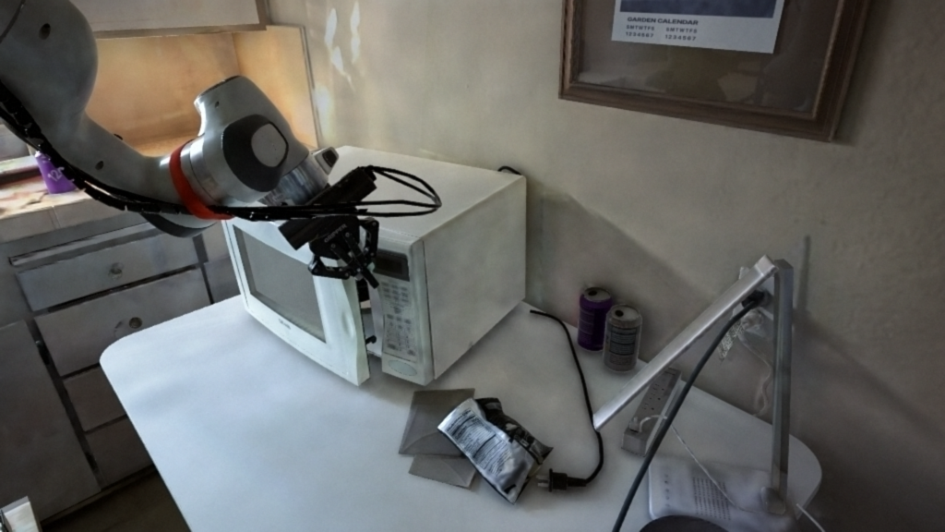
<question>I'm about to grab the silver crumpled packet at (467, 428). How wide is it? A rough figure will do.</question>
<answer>about 10cm</answer>
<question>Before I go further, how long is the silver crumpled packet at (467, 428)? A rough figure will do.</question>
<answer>about 16cm</answer>
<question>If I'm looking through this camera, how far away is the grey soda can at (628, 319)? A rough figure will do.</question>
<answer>about 105cm</answer>
